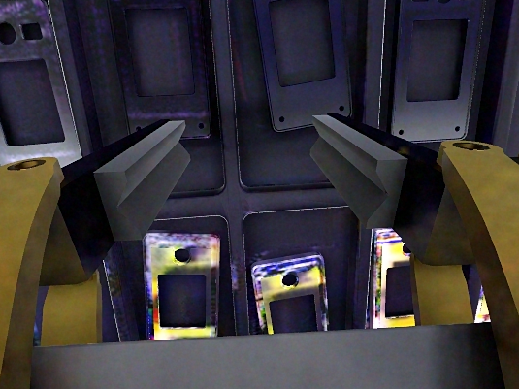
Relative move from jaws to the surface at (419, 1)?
Right 10.1 cm / up 6.8 cm / forward 4.4 cm.
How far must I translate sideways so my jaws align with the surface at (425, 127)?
Right 11.5 cm.
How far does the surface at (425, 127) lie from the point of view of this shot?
~16.6 cm.
